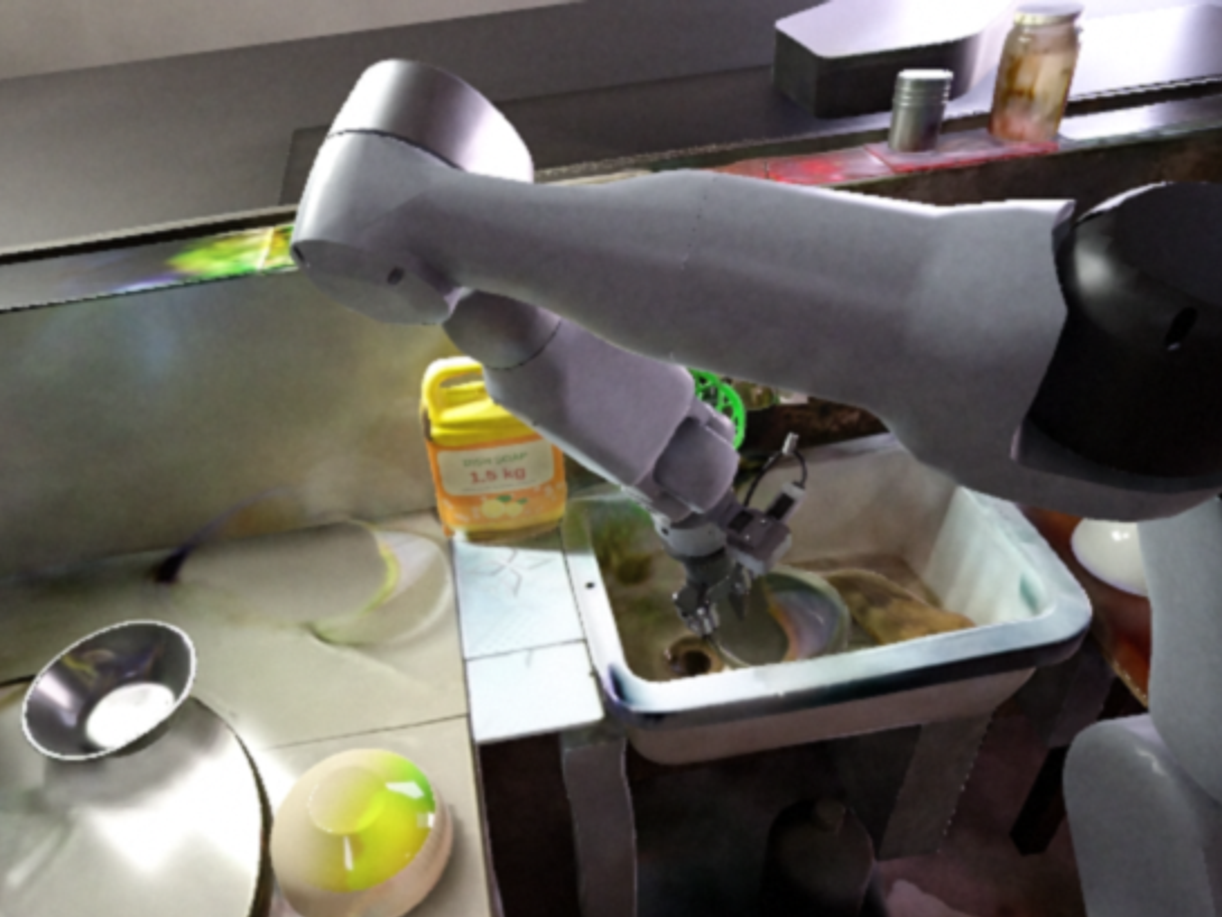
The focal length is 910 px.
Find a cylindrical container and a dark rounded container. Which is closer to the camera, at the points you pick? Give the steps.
Cylindrical container: at (1037, 102), depth ≈ 94.8 cm
Dark rounded container: at (806, 888), depth ≈ 125.4 cm
Compare the depths: 94.8 < 125.4
Answer: cylindrical container
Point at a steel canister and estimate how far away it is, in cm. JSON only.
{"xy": [909, 122], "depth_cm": 96.4}
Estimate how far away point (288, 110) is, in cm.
140.7
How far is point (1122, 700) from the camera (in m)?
1.19
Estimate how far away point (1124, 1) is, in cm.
143.3
